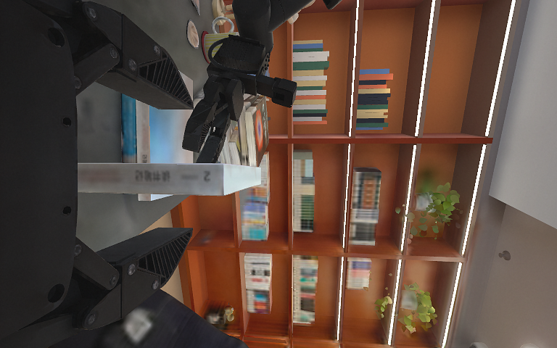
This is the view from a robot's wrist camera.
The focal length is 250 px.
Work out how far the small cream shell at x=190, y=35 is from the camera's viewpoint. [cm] Approximately 62.6 cm.
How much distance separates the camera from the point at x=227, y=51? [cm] Approximately 49.1 cm.
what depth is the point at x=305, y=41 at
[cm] Approximately 163.7 cm.
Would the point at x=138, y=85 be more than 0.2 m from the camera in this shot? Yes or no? No.
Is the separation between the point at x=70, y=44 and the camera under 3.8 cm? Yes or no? No.
